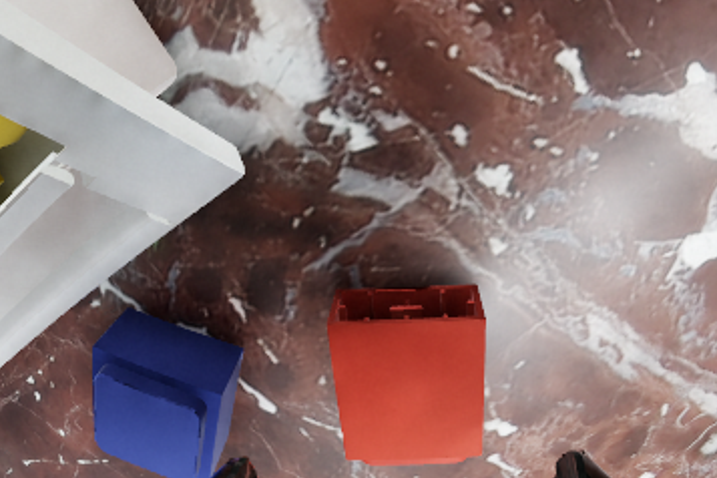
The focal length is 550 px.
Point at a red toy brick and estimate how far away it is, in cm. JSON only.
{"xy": [404, 412], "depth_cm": 11.2}
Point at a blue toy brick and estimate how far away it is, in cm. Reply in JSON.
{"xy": [143, 370], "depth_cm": 10.5}
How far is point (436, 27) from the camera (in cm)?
10.7
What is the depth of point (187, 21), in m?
0.105
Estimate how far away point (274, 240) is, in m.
0.118
